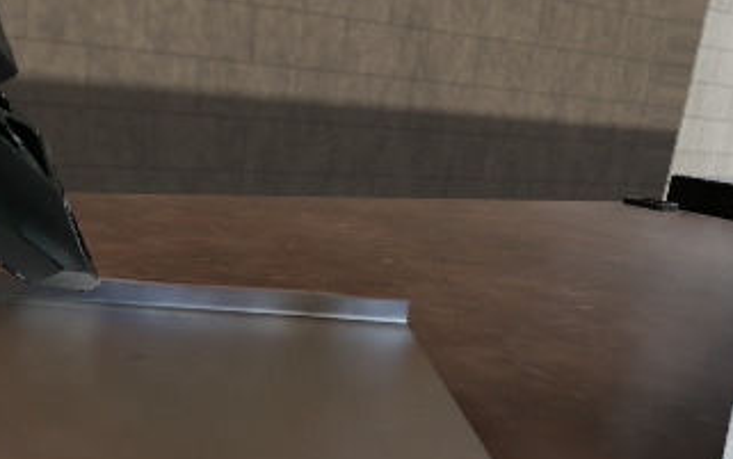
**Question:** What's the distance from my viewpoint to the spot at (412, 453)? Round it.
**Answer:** 11 inches or so.

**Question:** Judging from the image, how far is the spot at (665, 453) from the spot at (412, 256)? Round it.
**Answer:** roughly 14 inches

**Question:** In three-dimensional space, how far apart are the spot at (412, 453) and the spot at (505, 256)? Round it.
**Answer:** 17 inches or so.

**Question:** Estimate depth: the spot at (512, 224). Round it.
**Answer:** 35 inches or so.

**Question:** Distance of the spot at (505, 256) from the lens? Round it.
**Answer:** Roughly 27 inches.

